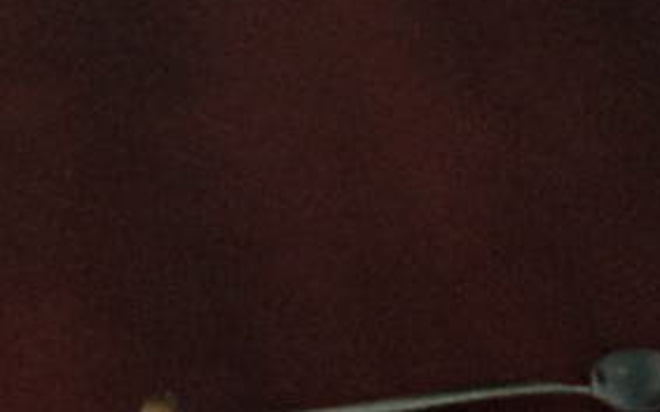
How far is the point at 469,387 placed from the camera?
829 millimetres

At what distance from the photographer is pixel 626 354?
855mm

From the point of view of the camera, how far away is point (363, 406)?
32.33 inches

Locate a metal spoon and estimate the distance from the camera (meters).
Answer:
[628,387], 0.851 meters

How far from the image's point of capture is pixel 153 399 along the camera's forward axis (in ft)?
1.62

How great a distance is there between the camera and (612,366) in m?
0.85

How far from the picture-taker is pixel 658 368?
854 millimetres
